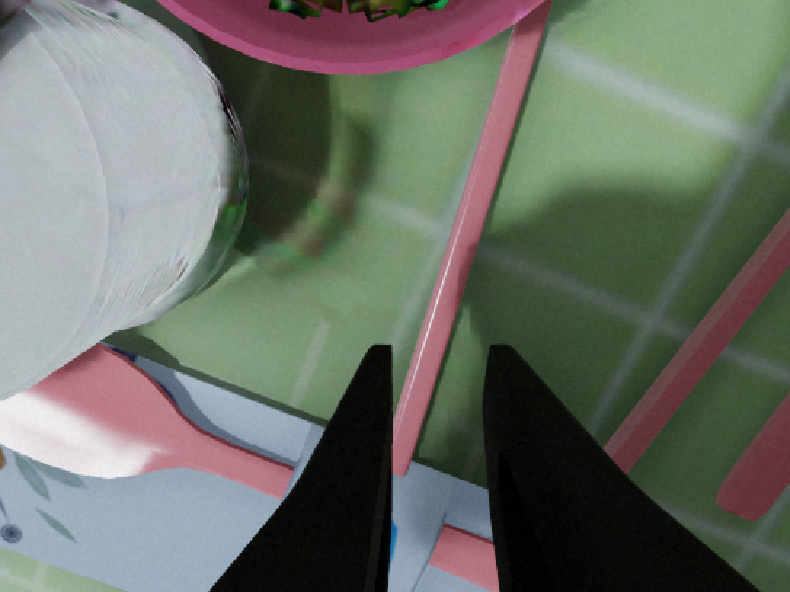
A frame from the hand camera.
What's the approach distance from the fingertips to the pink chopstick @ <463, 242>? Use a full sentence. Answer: For the fingertips to be even with the pink chopstick @ <463, 242>, the arm must advance 3.8 centimeters.
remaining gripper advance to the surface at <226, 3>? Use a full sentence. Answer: The surface at <226, 3> lies ahead of the gripper tips, along the gripper axis, by 2.7 centimeters.
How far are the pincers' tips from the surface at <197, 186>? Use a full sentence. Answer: Measured at the fingertips, my distance to the surface at <197, 186> is 5.3 centimeters.
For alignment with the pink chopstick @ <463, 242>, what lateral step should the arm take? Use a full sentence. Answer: To line the gripper up with the pink chopstick @ <463, 242>, it needs to move 0.7 centimeters right.
